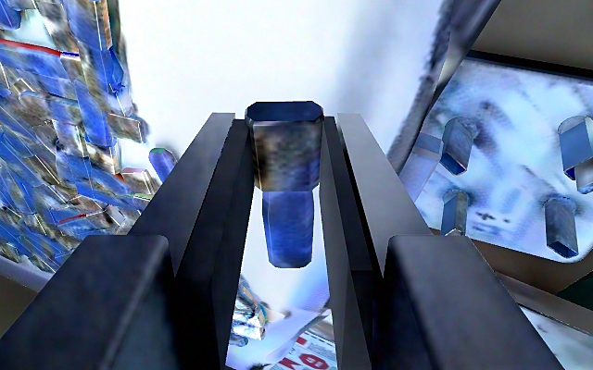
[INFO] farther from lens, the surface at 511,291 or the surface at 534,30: the surface at 511,291
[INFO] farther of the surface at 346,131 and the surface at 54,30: the surface at 54,30
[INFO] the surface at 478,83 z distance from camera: 24.6 centimeters
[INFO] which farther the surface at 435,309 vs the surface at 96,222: the surface at 96,222
